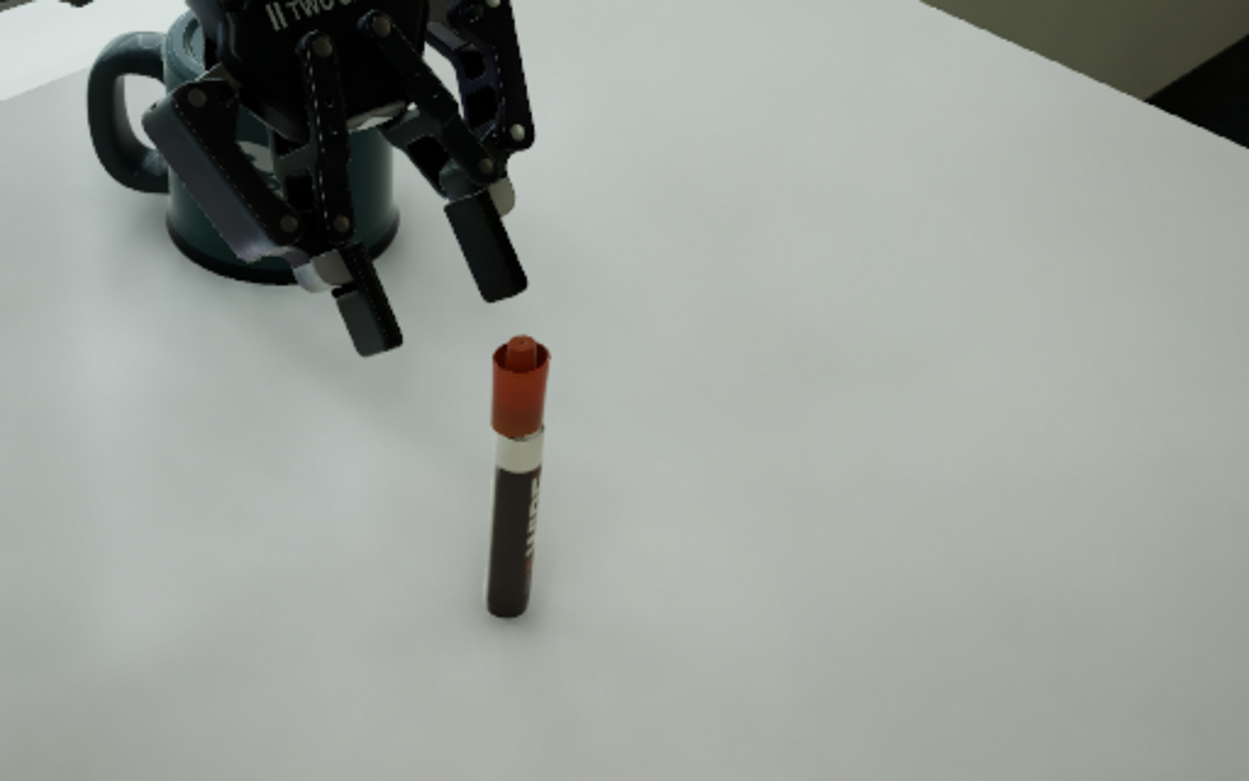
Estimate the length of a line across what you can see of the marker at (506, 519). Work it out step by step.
Physical size ~ 1.7 cm
Edges: (487, 518), (536, 522)
Size in the image = sqrt((536 - 487)**2 + (522 - 518)**2) = 49 px
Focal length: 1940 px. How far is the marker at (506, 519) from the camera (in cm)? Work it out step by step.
Distance from the camera = focal length * physical size / size in the image = 1940 * 1.7 / 49 = 67.3 cm
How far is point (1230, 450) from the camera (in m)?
0.821
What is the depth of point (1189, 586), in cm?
75.2
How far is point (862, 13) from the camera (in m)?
1.103
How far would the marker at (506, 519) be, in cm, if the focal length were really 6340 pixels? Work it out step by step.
Distance from the camera = focal length * physical size / size in the image = 6340 * 1.7 / 49 = 220.0 cm
